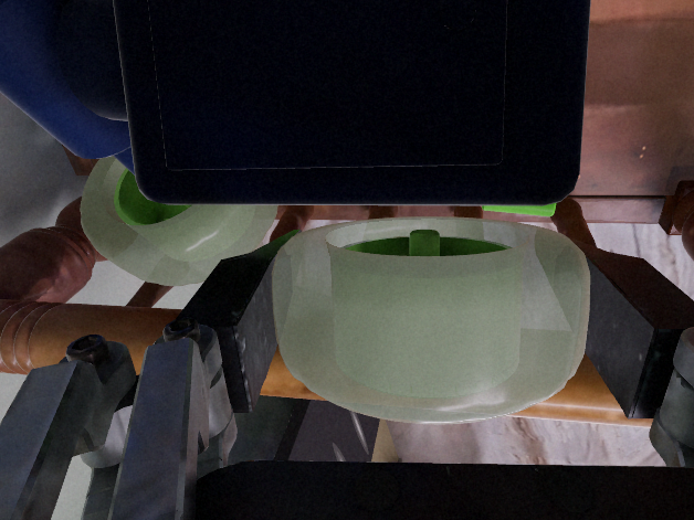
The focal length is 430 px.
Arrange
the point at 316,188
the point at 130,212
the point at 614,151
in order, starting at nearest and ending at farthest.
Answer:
the point at 316,188 → the point at 130,212 → the point at 614,151

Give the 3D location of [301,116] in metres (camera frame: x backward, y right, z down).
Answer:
(-0.084, -0.009, -0.028)

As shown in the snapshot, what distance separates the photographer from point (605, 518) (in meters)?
0.04

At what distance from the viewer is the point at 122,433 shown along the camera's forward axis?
0.232 ft

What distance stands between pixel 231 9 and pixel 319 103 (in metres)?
0.03

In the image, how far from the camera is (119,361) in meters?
0.07

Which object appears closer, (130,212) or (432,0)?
(432,0)

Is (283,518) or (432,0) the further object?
(432,0)

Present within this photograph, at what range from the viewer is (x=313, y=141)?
8.5 cm

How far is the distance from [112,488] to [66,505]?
73.5 cm

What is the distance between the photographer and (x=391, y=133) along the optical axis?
3.14 inches

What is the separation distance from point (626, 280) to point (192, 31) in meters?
0.10

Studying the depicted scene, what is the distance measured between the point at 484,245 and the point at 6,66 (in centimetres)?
12.4

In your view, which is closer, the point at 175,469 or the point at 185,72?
the point at 175,469

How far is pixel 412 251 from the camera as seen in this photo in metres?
0.10

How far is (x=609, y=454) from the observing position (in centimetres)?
129.5

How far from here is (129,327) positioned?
343 mm

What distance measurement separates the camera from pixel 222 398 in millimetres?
75

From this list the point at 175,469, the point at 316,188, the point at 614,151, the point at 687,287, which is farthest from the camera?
the point at 687,287

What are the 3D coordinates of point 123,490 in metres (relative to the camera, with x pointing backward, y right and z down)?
(-0.041, -0.020, 0.021)

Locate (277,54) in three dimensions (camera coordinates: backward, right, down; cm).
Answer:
(-8.3, -1.3, -4.0)

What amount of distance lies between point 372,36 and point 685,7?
436 mm
